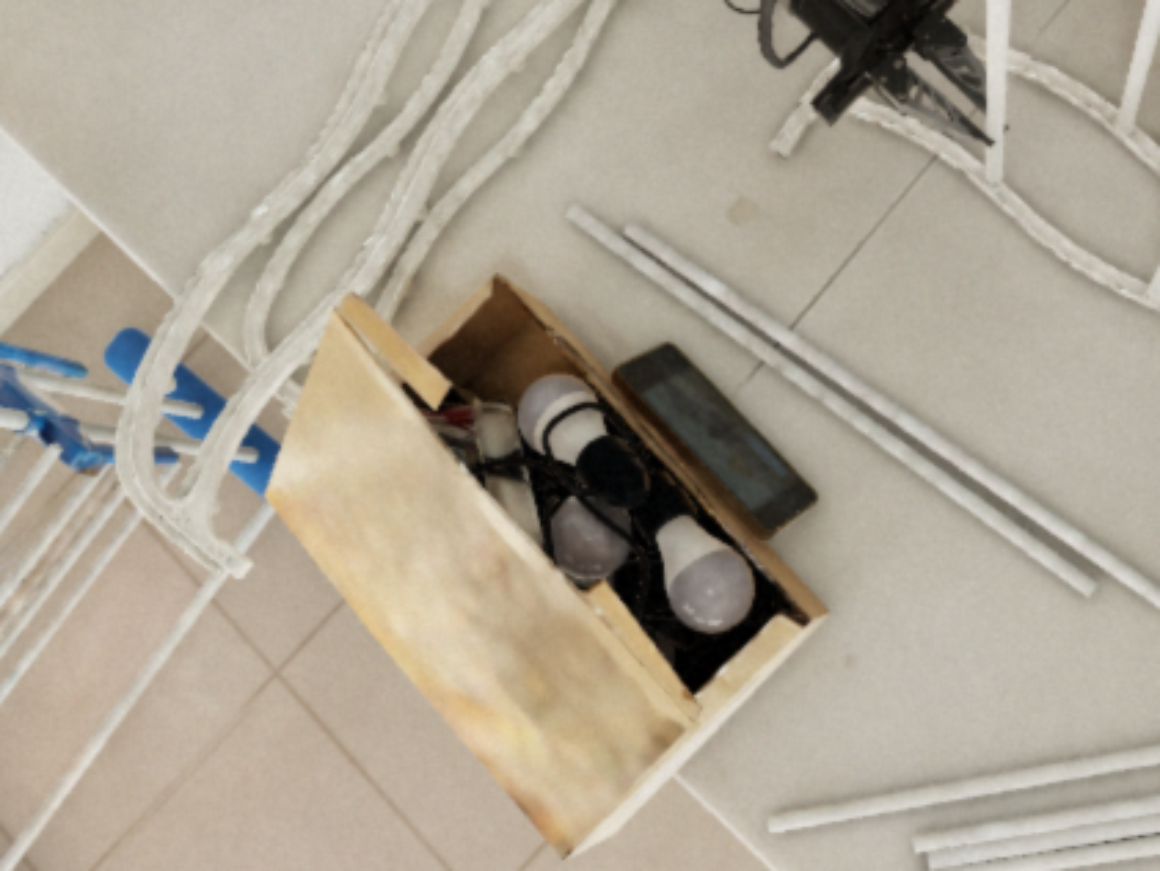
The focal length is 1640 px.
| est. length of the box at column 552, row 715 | 0.37m |
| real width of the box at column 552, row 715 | 0.24m |
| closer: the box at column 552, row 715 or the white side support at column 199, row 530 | the box |
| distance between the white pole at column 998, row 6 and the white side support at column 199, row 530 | 0.78m |
